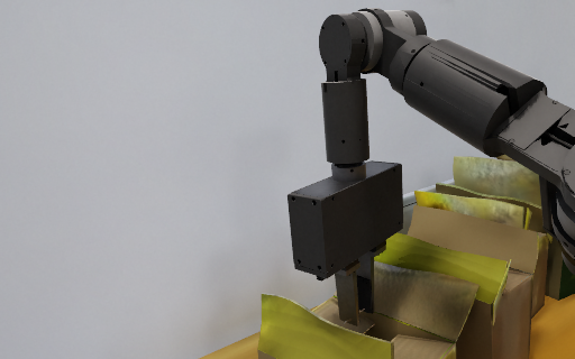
**Question:** For this image, determine the depth of point 558,159. Reply in plain English.
**Answer:** About 304 millimetres from the camera.

**Question:** Which is the closer of the two, point 381,71 or point 475,122? Reply in plain English.
**Answer:** Going with point 475,122.

**Question:** From the camera's point of view, how much farther is point 428,343 than point 340,158? Reply in plain English.
**Answer:** Around 75 millimetres, I think.

**Question:** Distance to point 399,341 exceeds distance to point 347,176 by how much? Reply in plain English.
**Answer:** By about 91 millimetres.

